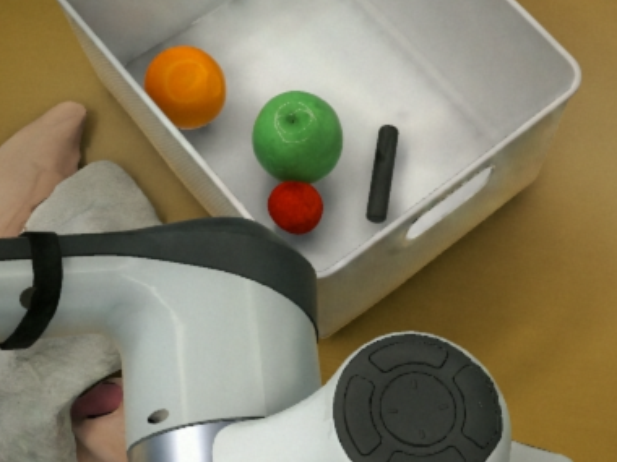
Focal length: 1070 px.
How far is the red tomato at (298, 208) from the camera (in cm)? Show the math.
Physical size ≈ 4.8 cm
Opposite edges: (268, 208), (323, 208)
Size in pixels = 323 - 268 = 55 px
Depth = focal length · physical size / size in pixels = 1070 · 4.8 / 55 = 93.4 cm
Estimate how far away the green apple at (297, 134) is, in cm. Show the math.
Physical size ≈ 7.9 cm
Opposite edges: (297, 91), (297, 181)
Size in pixels = 181 - 91 = 90 px
Depth = focal length · physical size / size in pixels = 1070 · 7.9 / 90 = 93.9 cm
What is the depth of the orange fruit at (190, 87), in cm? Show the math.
Physical size ≈ 7.5 cm
Opposite edges: (160, 53), (215, 116)
Size in pixels = √((215 - 160)² + (116 - 53)²) = 84 px
Depth = focal length · physical size / size in pixels = 1070 · 7.5 / 84 = 95.5 cm
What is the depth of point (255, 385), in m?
0.478
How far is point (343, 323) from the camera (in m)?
0.929
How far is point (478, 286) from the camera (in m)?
0.955
